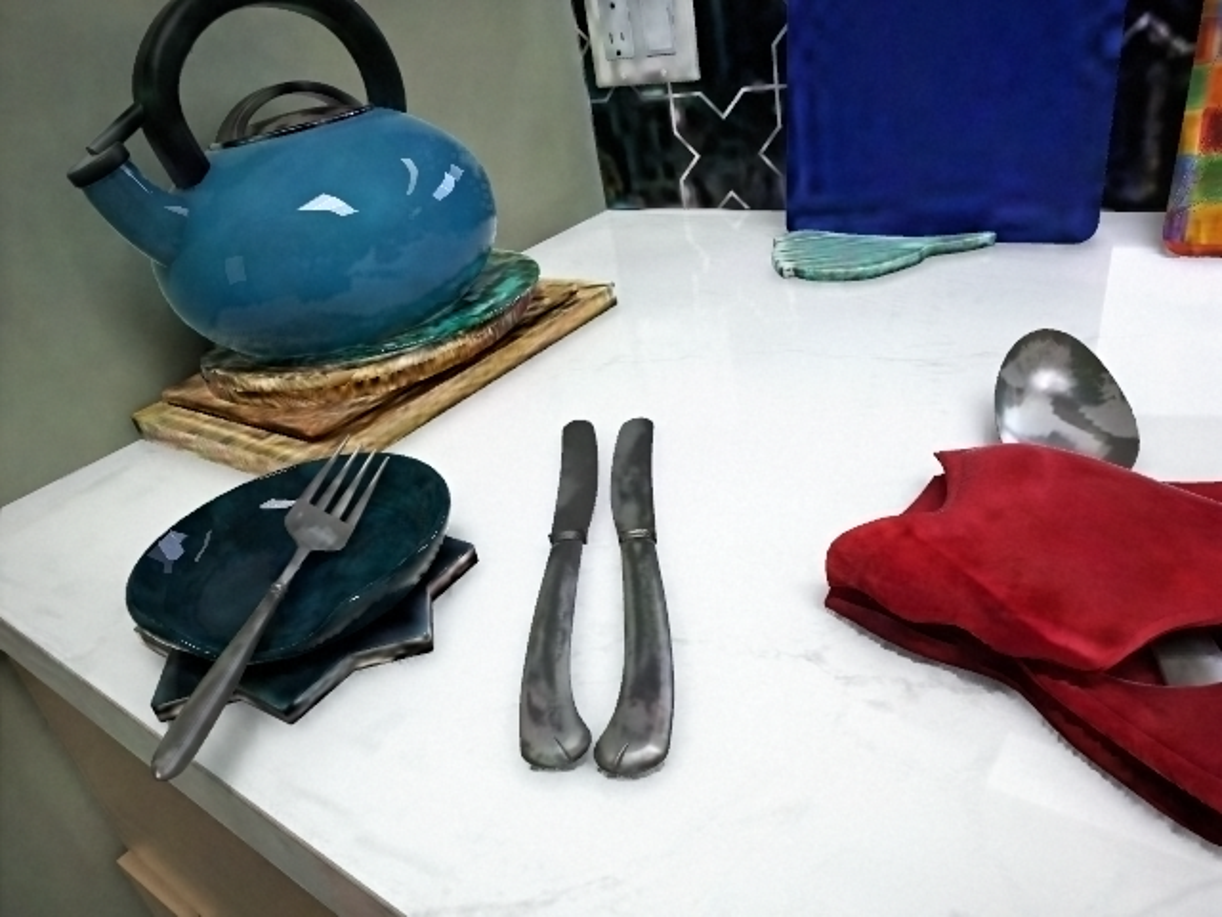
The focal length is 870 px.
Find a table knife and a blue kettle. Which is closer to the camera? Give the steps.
Table knife: pixel (638, 738), depth ≈ 26.4 cm
Blue kettle: pixel (275, 281), depth ≈ 45.0 cm
Depths: 26.4 < 45.0
Answer: table knife
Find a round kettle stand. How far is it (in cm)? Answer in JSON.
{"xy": [277, 381], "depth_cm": 49.2}
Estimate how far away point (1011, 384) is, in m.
0.39
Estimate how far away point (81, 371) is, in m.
0.53
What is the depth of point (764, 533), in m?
0.36
